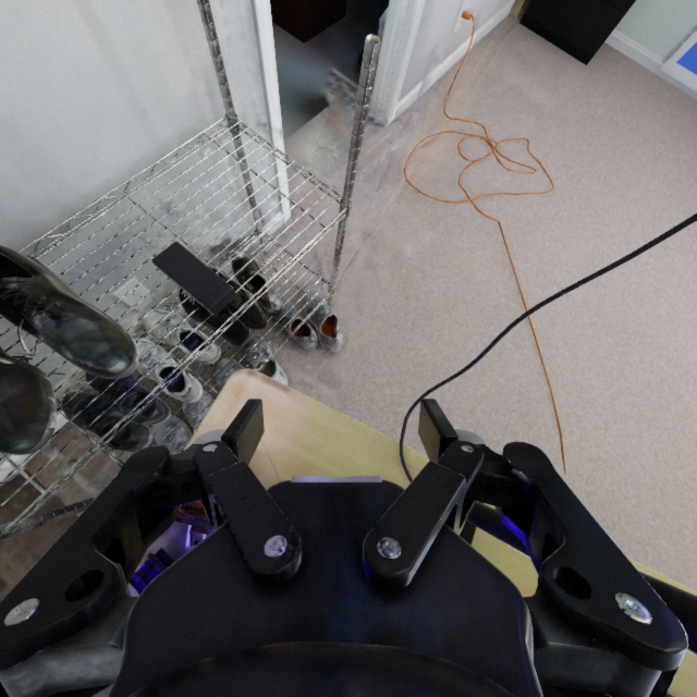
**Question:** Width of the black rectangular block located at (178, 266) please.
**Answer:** Approximately 65 millimeters.

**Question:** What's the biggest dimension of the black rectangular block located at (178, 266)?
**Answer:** Approximately 162 millimeters.

